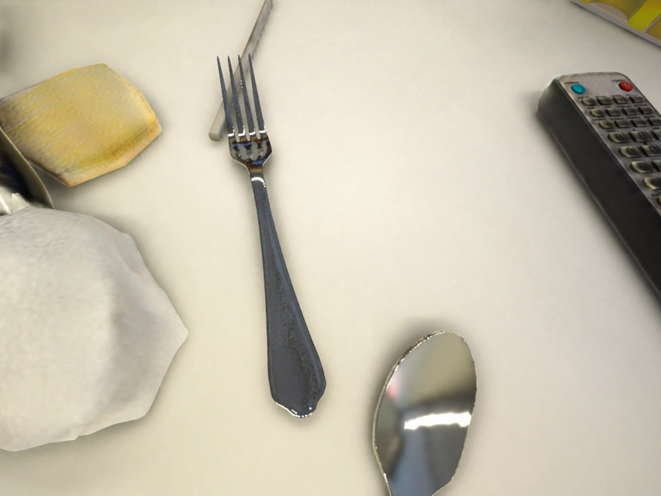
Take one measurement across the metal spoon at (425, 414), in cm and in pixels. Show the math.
Real span ~ 3.4 cm
Edges: (378, 402), (469, 425)
Apparent span = sqrt((469 - 378)**2 + (425 - 402)**2) = 94 px
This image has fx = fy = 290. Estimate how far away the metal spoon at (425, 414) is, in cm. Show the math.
Distance from the camera = focal length * real span / apparent span = 290 * 3.4 / 94 = 10.5 cm
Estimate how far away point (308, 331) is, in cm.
12.5
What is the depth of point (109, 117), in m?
0.158
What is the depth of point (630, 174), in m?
0.142
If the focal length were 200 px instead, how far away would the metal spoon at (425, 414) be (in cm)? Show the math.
Distance from the camera = focal length * real span / apparent span = 200 * 3.4 / 94 = 7.2 cm
